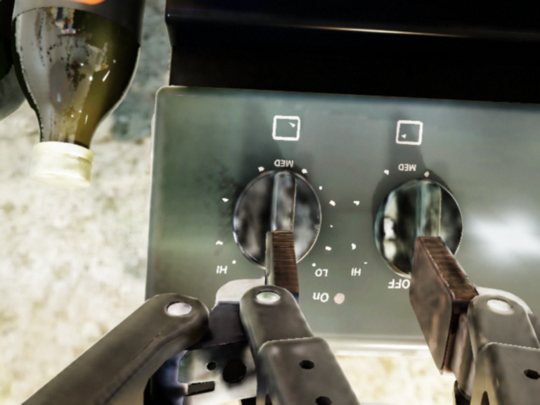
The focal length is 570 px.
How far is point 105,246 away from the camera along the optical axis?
401 millimetres

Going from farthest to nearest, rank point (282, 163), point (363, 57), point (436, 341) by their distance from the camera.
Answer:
point (363, 57) > point (282, 163) > point (436, 341)

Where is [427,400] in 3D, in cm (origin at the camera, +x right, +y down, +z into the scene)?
(10.7, 13.5, 38.9)

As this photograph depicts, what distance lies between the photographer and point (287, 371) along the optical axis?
0.09 m

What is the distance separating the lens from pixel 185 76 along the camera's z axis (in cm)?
38.2

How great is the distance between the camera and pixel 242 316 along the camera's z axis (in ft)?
0.39

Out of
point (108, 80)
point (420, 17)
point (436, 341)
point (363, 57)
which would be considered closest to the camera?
point (436, 341)

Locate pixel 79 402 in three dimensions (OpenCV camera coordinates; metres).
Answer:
(-0.029, 0.031, 0.088)

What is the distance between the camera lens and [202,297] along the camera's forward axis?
1.022 feet

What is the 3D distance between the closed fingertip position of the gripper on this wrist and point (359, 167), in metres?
0.15

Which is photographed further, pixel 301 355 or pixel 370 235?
pixel 370 235

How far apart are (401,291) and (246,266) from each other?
0.286ft

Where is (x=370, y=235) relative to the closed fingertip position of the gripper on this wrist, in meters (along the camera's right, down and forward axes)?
(0.032, 0.000, 0.145)

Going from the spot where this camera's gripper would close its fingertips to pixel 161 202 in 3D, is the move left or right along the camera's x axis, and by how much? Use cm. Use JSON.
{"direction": "left", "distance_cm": 8.2}

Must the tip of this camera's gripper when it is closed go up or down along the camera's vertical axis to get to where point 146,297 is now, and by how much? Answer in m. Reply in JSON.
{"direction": "down", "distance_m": 0.034}

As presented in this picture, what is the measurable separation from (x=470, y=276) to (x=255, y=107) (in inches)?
5.98

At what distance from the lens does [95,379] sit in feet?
0.31

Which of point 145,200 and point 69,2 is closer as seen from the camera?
point 69,2

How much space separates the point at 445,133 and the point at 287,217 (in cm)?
10.3

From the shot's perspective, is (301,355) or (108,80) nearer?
(301,355)

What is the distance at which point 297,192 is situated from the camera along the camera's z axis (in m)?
0.30

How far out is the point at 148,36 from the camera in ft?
1.45

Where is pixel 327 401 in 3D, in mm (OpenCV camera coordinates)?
(9, 30, 86)

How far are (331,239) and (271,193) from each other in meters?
0.04

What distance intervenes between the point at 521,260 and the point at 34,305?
312 millimetres

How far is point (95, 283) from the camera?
39.5 cm

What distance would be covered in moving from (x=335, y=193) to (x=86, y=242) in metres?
0.19
